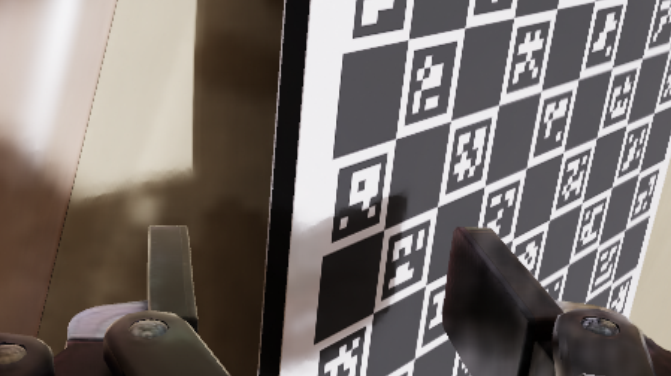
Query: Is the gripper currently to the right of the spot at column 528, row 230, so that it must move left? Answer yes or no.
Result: No.
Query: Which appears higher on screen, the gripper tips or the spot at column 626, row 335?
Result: In the picture, the gripper tips appear higher than the spot at column 626, row 335.
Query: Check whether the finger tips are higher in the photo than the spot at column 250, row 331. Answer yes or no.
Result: Yes.
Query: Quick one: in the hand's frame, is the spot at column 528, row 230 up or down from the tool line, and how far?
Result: Move 0.020 m down.
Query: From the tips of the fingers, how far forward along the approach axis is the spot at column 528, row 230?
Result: Around 0.060 m to go.
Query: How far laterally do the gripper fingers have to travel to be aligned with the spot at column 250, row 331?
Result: 0.008 m to the left, roughly.
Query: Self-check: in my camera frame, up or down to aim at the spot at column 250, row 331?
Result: That's a move down.
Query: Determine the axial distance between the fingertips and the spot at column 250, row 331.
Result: Close to 0.039 m.
